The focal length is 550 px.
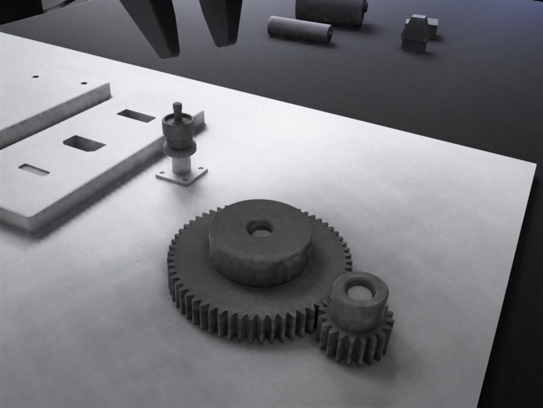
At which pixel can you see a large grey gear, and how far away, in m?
(304, 252), 0.175 m

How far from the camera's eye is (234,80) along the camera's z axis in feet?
1.200

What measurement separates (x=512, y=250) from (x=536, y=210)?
0.047 metres

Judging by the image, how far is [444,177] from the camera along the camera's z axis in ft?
0.842

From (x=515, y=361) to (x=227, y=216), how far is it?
0.336 ft

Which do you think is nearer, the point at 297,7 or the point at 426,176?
the point at 426,176

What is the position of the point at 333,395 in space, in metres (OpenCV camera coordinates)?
(0.017, 0.053, 0.153)

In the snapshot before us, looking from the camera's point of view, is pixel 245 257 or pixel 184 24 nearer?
pixel 245 257

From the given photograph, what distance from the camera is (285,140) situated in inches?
11.07

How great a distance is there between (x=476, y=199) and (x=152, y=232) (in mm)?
139

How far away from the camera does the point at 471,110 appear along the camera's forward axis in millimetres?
341

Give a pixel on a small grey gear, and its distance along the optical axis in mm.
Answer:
(350,331), 158 mm

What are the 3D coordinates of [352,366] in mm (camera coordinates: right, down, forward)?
(24, 47, 161)

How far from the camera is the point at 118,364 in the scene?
0.519ft

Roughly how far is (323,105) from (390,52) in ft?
0.408

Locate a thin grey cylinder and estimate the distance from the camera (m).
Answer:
[303,32], 0.436 m

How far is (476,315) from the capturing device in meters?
0.181

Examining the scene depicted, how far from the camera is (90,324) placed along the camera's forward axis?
17.1 centimetres

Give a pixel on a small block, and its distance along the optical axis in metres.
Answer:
(412,38), 0.428 metres

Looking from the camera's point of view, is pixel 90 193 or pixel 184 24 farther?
pixel 184 24

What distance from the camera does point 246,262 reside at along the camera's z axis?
6.61 inches
